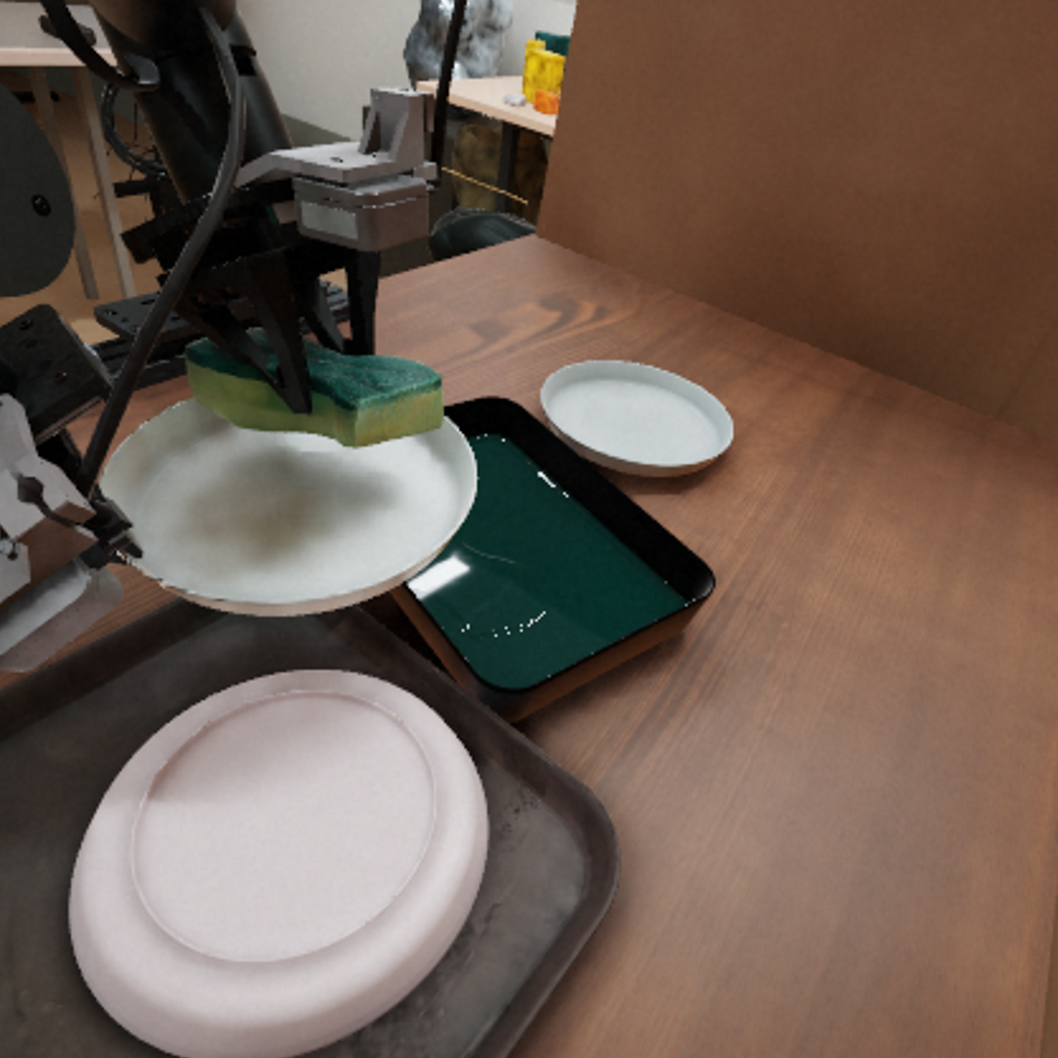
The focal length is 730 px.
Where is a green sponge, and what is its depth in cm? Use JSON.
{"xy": [376, 394], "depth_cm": 34.8}
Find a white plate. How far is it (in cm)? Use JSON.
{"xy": [237, 929], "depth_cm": 29.9}
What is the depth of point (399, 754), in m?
0.372
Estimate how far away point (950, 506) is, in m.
0.694
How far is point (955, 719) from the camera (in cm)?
48.5
